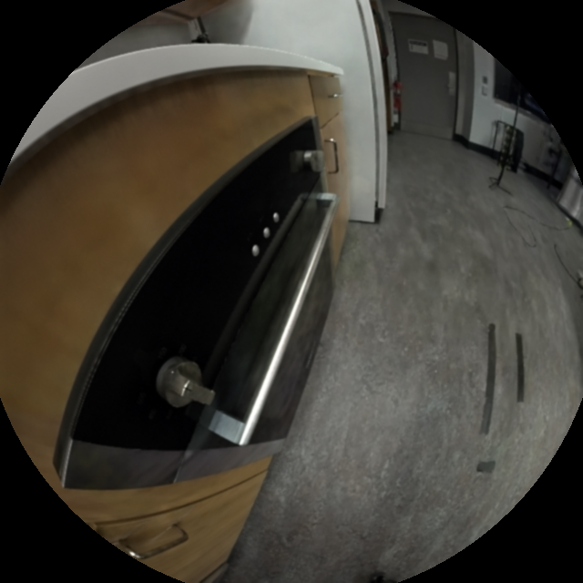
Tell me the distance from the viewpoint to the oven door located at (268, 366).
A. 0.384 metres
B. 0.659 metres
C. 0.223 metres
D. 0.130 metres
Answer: C. 0.223 metres
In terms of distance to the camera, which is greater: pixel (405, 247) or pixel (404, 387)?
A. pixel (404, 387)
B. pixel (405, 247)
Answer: B. pixel (405, 247)
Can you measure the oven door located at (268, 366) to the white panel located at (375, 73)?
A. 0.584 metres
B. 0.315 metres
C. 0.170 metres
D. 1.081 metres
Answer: D. 1.081 metres
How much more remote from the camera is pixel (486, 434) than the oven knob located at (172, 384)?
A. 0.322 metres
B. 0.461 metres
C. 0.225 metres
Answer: A. 0.322 metres
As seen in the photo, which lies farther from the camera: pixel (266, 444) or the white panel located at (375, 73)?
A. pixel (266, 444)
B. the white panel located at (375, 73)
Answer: B. the white panel located at (375, 73)
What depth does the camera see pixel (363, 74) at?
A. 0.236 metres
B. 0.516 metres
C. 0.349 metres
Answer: B. 0.516 metres
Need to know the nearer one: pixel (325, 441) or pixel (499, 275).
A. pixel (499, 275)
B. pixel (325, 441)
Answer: B. pixel (325, 441)
